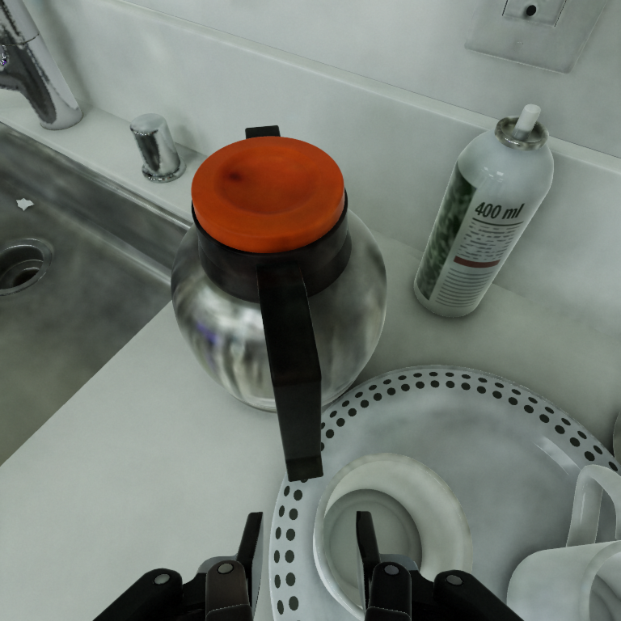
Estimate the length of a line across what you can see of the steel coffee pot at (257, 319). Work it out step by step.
Physical span ≈ 13.6 cm
Opposite edges: (186, 345), (382, 328)
Span in the image = sqrt((382 - 186)^2 + (345 - 328)^2) = 197 px
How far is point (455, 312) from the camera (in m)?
0.381
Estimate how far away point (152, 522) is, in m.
0.293
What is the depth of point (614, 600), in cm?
24.4
